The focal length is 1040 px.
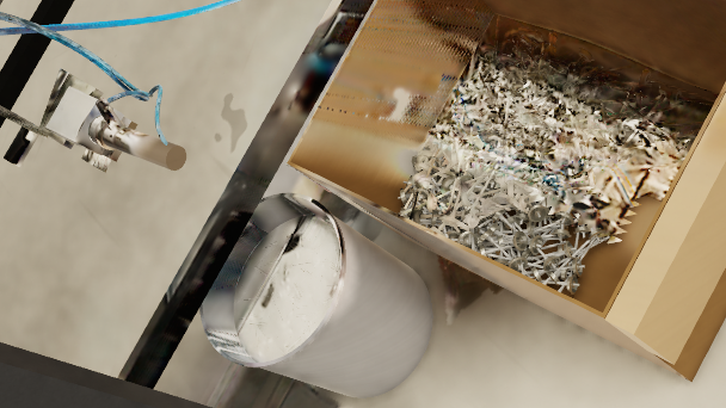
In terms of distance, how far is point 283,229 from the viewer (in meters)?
1.700

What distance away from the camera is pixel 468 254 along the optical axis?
1.382 metres

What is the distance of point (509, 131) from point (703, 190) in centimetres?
50.0

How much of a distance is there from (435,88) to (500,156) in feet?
0.586

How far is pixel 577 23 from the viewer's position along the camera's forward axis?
5.365ft

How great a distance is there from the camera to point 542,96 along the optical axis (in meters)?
1.661

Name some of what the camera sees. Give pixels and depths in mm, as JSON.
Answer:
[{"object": "bucket", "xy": [361, 337], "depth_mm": 1577}, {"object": "pneumatic machine", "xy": [74, 122], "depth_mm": 1106}]

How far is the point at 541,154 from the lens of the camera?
1641 millimetres

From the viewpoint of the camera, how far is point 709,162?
121.4 cm

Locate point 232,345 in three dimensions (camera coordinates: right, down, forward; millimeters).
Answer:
(-206, 223, 1634)

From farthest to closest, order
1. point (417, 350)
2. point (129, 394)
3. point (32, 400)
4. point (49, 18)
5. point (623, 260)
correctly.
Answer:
1. point (49, 18)
2. point (417, 350)
3. point (623, 260)
4. point (129, 394)
5. point (32, 400)

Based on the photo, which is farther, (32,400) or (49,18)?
(49,18)

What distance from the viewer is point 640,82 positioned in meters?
1.620

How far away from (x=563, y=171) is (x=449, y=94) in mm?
263

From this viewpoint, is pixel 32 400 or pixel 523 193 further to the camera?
pixel 523 193

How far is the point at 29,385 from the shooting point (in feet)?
3.752

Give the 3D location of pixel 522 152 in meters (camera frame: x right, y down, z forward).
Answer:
(0.253, -0.083, 1.651)

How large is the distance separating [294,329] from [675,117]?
67.5cm
